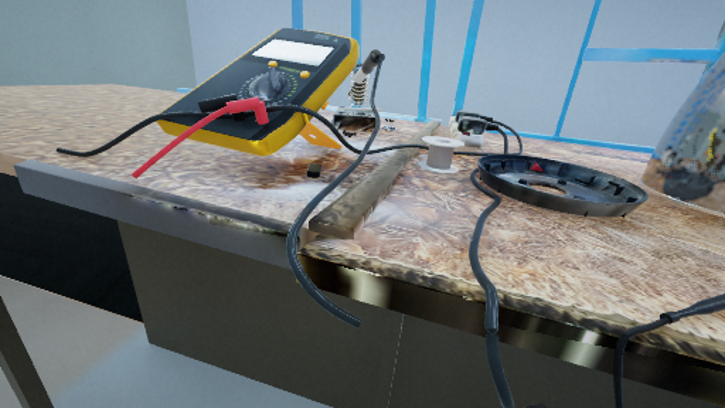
**The black cord at [493, 316] and the yellow multimeter at [286, 70]: which is further from the camera?**
the yellow multimeter

**which one closer to camera, the black multimeter probe at [700, 309] or the black round cover at [510, 179]?**
the black multimeter probe

**Is the spot at pixel [476, 241] more distant from the camera than 390 millimetres?**
no

**What's the z-distance of the solder spool at [441, 153] from the camera?**
about 396 millimetres

**The soldering iron stand at [366, 122]: less than 340 millimetres from camera?**
no

**What's the length of the vector from the yellow multimeter at [286, 70] to the black round cover at [510, 179]?**
about 293 millimetres

**Depth reading at the power cord at [300, 218]?**
about 210 millimetres

